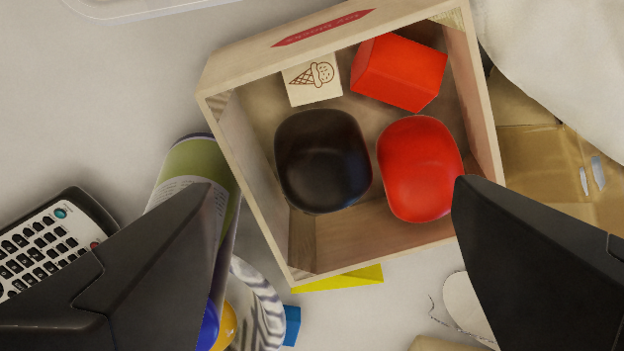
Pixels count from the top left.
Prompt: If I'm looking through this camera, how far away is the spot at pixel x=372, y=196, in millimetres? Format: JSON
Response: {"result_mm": 346}

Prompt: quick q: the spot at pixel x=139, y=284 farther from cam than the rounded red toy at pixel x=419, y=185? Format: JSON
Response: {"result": false}

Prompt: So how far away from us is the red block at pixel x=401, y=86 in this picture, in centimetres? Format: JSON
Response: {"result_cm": 27.0}

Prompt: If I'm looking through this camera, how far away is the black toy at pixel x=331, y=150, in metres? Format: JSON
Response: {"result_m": 0.273}

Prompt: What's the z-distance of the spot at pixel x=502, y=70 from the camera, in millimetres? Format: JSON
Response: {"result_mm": 251}

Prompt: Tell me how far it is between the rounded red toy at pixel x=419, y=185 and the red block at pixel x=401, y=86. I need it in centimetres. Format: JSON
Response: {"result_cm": 5.4}

